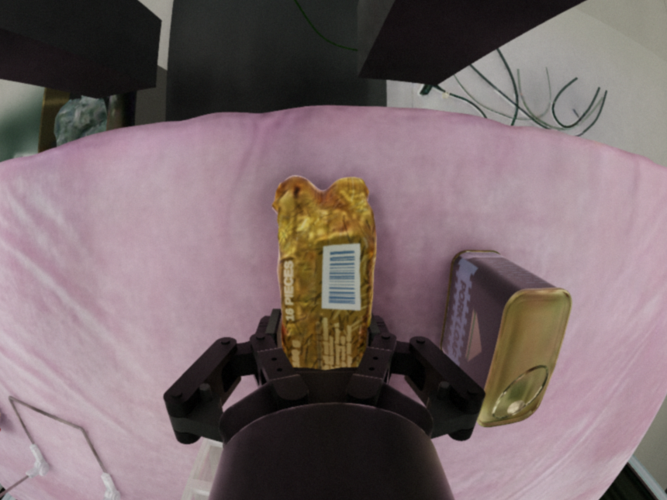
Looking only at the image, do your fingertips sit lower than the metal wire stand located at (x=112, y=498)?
no
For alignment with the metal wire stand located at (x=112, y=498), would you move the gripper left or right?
left
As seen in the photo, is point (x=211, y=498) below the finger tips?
yes
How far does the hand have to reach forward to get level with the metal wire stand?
0.6in
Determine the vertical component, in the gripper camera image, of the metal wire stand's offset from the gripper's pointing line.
11.9in down
